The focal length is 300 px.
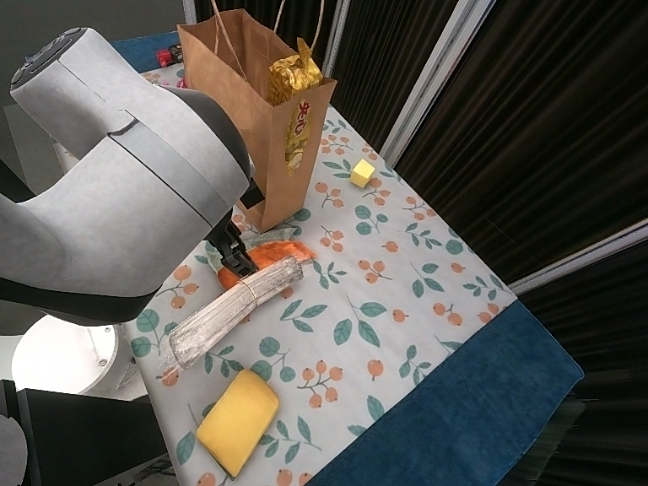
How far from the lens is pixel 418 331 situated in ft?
1.682

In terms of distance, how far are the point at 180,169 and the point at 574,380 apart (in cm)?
65.6

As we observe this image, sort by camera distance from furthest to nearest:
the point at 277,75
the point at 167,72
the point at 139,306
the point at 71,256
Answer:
1. the point at 167,72
2. the point at 277,75
3. the point at 139,306
4. the point at 71,256

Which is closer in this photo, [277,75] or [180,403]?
[277,75]

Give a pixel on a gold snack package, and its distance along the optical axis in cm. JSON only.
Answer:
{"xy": [305, 73], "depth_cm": 36.0}

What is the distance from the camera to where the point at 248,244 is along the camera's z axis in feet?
1.621

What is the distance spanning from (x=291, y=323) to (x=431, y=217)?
0.365m

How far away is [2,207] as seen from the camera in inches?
4.37

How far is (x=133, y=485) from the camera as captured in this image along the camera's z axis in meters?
0.829

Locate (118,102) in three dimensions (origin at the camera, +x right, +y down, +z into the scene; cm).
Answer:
(-13.2, -9.0, 17.7)

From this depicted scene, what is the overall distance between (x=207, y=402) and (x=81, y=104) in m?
0.373

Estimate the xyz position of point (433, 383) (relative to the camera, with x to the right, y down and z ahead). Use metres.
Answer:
(0.161, 0.213, 0.477)

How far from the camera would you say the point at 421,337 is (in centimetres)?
50.8

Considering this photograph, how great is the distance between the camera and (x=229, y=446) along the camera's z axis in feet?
1.149

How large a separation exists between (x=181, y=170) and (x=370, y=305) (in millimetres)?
404

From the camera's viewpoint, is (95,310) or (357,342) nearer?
(95,310)

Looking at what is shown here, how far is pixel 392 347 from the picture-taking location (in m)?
0.488

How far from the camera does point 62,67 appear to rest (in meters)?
0.171

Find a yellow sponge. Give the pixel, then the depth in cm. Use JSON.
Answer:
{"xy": [223, 431], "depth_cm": 35.5}
